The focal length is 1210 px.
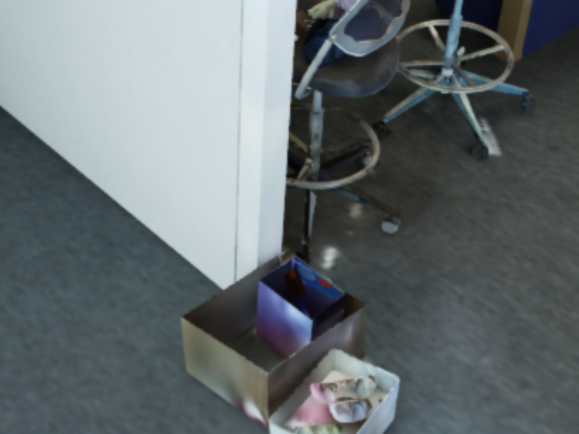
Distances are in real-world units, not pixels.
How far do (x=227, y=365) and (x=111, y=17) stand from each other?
121.9cm

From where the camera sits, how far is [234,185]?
3909 mm

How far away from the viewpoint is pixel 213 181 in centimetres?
399.7

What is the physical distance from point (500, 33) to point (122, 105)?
195.9 centimetres

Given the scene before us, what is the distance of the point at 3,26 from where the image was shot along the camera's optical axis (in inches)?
183.50

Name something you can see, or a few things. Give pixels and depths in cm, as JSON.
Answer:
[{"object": "office chair", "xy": [365, 68], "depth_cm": 405.3}]

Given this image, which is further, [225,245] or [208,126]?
[225,245]

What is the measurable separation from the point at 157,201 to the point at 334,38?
0.983m

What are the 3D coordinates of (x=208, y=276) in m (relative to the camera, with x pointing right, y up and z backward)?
(-0.287, -0.212, -4.307)

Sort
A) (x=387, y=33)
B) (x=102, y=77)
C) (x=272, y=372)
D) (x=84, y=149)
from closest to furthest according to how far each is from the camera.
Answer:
(x=272, y=372)
(x=387, y=33)
(x=102, y=77)
(x=84, y=149)

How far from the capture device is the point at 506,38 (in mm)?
5377

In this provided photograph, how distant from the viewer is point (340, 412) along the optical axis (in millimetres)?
3643

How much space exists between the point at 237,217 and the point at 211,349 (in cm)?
46.9

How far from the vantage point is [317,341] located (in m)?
3.782

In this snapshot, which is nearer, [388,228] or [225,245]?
[225,245]

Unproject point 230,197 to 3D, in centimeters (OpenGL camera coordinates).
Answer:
(-19.4, 6.5, -395.9)

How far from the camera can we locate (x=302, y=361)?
3.768 m

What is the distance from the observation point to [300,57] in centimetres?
405.2
